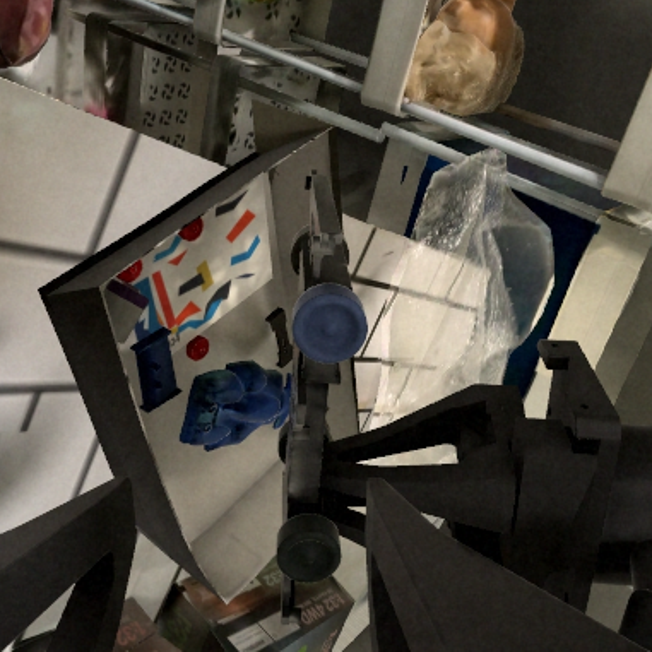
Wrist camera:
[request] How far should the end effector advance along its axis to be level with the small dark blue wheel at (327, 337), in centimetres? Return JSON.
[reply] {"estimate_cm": 7.6}
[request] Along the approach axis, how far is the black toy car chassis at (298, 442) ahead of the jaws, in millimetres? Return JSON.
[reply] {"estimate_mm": 93}
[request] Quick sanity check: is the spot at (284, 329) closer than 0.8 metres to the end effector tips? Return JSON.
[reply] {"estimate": true}
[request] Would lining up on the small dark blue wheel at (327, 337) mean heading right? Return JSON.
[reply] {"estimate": true}
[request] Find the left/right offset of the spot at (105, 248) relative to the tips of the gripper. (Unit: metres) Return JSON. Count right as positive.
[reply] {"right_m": -0.085}
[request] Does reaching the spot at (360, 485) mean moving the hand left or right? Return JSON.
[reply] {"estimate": "right"}
